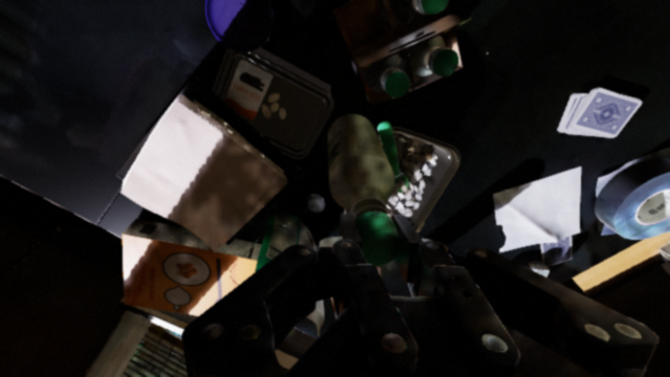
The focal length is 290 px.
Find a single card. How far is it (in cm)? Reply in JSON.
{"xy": [548, 252], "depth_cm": 64.6}
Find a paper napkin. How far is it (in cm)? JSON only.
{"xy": [538, 202], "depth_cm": 57.6}
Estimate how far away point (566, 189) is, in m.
0.561
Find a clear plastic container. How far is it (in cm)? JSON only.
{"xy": [240, 88], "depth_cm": 44.5}
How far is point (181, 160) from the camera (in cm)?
40.5
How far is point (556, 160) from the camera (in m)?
0.531
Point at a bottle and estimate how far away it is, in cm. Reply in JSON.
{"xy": [358, 181], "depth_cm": 19.0}
